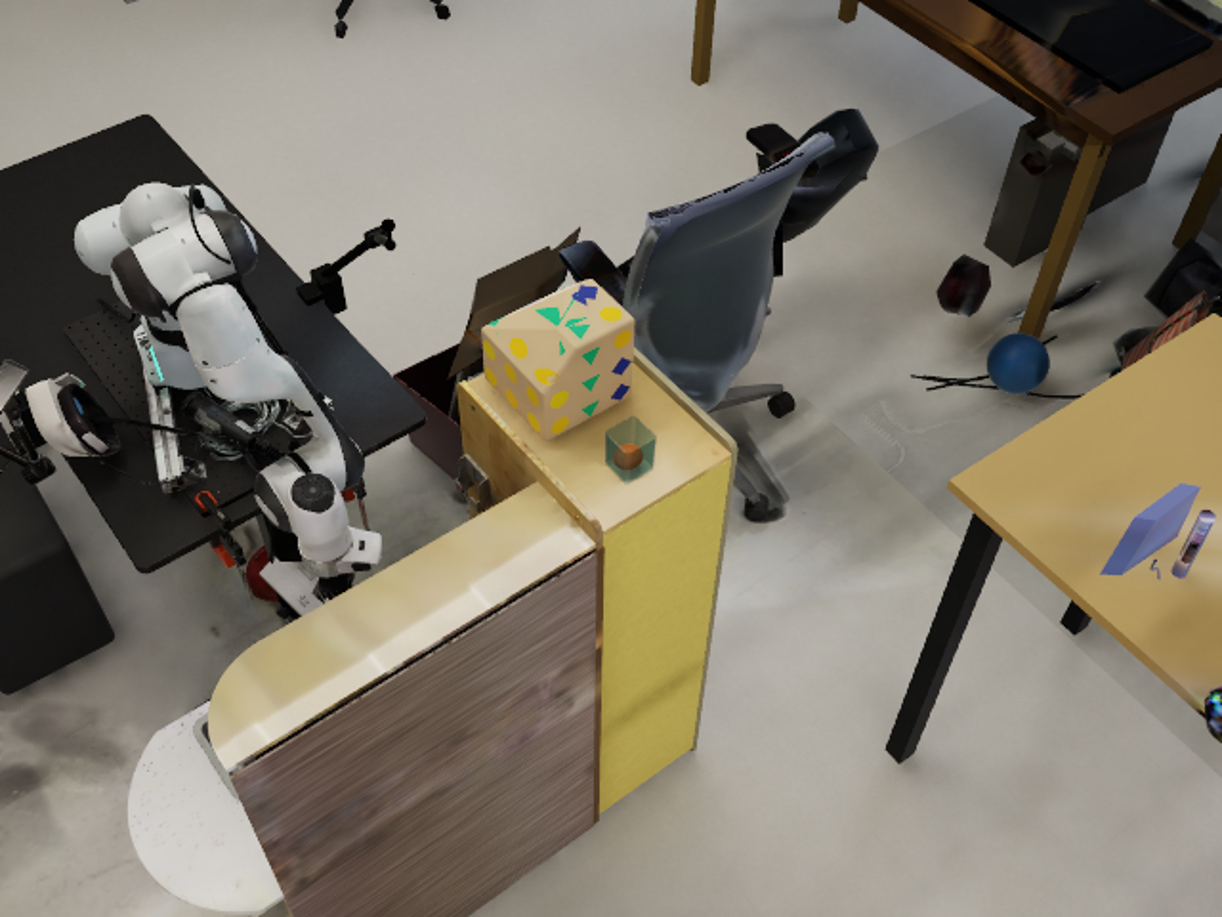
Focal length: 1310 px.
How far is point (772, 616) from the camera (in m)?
3.084
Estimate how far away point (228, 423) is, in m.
2.427
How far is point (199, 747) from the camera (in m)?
2.223
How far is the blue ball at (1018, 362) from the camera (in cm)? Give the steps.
Physical span ≈ 16.3 cm
Endpoints: (985, 362), (1049, 362)
Span in pixels = 1049 − 985 = 64 px
Depth = focal length × physical span / span in pixels = 1310 × 16.3 / 64 = 333.6 cm
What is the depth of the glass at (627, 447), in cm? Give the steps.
Physical span ≈ 9.4 cm
Endpoints: (609, 429), (650, 470)
Span in pixels = √((650 − 609)² + (470 − 429)²) = 58 px
Depth = focal length × physical span / span in pixels = 1310 × 9.4 / 58 = 212.3 cm
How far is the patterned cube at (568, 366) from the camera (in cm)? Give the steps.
Physical span ≈ 20.5 cm
Endpoints: (533, 302), (595, 414)
Span in pixels = √((595 − 533)² + (414 − 302)²) = 128 px
Depth = focal length × physical span / span in pixels = 1310 × 20.5 / 128 = 209.8 cm
